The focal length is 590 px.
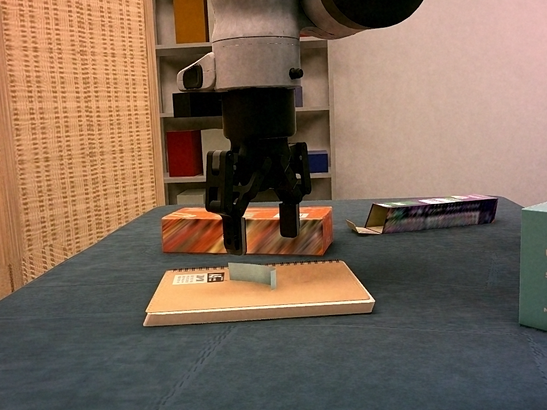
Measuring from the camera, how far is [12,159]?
1300 mm

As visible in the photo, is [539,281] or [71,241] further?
[71,241]

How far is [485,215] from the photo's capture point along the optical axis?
3.067ft

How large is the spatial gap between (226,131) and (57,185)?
0.939 metres

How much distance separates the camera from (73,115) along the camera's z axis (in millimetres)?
1439

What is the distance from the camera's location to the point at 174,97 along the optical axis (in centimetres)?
61.4

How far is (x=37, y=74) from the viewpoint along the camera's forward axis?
1.350 meters

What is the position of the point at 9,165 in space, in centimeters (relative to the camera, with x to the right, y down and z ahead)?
(-57.5, -8.6, 129.6)

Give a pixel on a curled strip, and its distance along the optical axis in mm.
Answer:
[268, 277], 617 mm

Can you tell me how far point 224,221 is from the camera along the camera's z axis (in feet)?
1.908

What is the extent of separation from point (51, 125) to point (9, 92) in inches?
4.89

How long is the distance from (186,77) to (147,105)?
3.522ft

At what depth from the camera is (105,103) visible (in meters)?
1.522

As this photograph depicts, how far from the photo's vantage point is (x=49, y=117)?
1383 mm

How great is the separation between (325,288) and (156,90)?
1208 mm

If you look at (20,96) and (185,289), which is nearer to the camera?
(185,289)

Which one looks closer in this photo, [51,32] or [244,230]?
[244,230]

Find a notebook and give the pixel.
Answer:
(181,307)

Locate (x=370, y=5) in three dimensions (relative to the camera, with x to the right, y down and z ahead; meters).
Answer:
(0.082, -0.169, 0.502)
